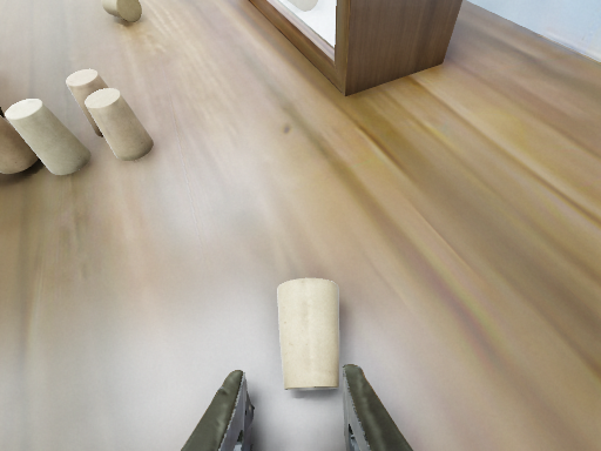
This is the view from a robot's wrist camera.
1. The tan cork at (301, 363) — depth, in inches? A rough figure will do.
I'd estimate 3 in.
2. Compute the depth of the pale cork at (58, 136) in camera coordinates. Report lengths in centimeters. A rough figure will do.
Somewhere near 15 cm.
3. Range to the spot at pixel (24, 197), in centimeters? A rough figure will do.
Approximately 15 cm.
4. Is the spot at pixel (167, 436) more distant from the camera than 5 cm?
yes
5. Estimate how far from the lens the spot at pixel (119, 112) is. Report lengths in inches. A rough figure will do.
Maybe 6 in.
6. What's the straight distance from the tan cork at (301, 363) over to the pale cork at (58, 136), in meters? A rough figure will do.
Straight line: 0.16 m.
